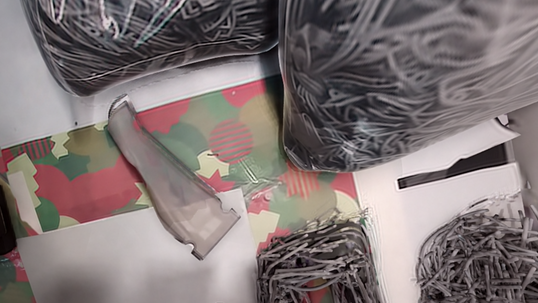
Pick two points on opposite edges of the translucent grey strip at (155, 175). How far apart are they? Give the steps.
Physical size ≈ 13.9 cm
Edge pixels: (107, 126), (220, 240)
Size in pixels = √((220 − 107)² + (240 − 126)²) = 161 px
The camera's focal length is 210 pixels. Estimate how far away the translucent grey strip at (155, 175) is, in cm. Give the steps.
Distance = focal length × physical size / size in pixels = 210 × 13.9 / 161 = 18.1 cm
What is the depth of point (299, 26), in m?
0.09
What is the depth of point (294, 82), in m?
0.11
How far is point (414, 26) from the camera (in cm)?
7.1
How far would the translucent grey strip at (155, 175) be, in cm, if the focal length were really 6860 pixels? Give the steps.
Distance = focal length × physical size / size in pixels = 6860 × 13.9 / 161 = 592.3 cm
